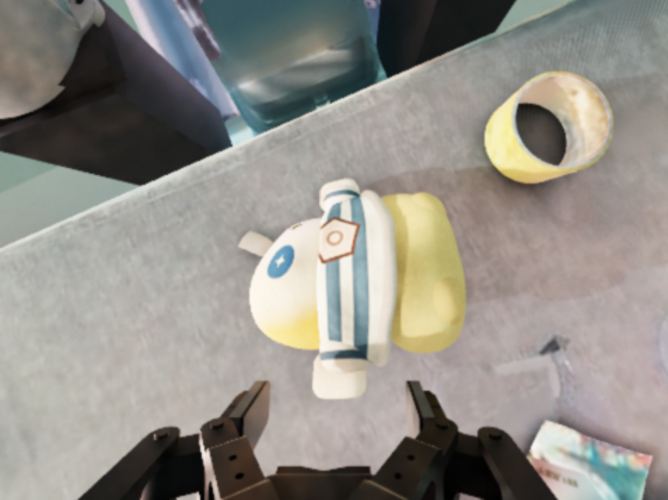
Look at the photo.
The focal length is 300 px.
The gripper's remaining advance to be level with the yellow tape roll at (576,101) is 8.7cm.
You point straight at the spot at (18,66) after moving 27.0cm left and 22.8cm up.
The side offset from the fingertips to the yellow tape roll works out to 20.6cm right.
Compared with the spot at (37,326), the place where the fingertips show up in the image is lower.
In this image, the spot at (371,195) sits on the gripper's right.
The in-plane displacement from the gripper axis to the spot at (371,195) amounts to 2.0cm right and 11.7cm up.
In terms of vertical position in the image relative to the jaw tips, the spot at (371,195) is further up.
